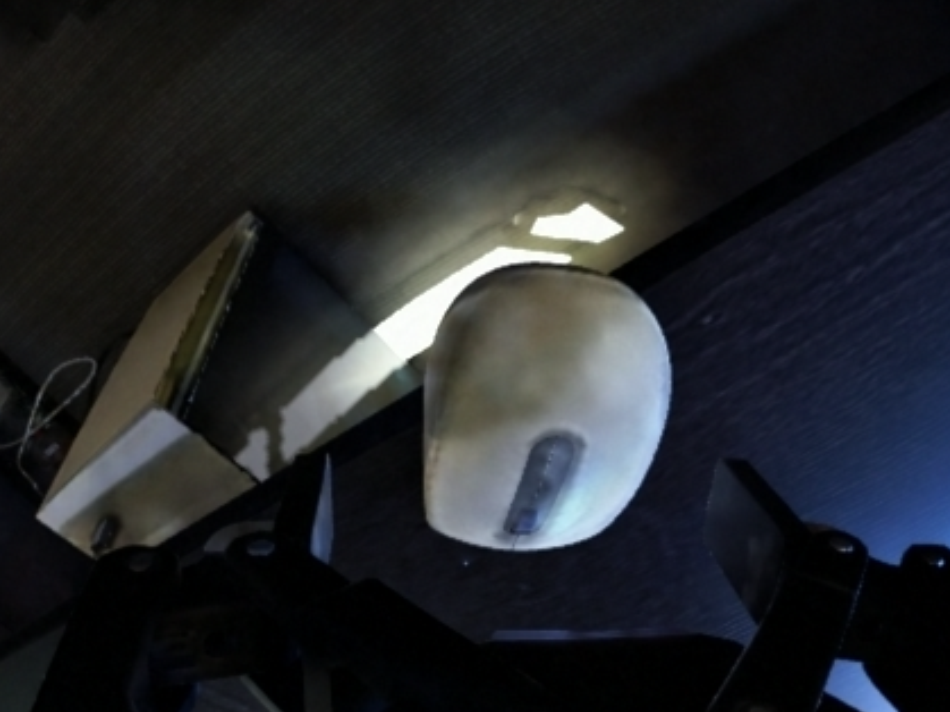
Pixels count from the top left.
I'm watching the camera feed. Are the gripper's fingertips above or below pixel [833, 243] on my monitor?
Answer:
Below.
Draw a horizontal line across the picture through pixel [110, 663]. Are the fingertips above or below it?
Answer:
Above.
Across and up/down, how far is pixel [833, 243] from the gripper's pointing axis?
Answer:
8.8 centimeters right / 5.6 centimeters up.
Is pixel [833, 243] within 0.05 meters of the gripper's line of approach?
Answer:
No.
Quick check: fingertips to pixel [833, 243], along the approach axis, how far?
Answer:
About 2.1 centimeters.
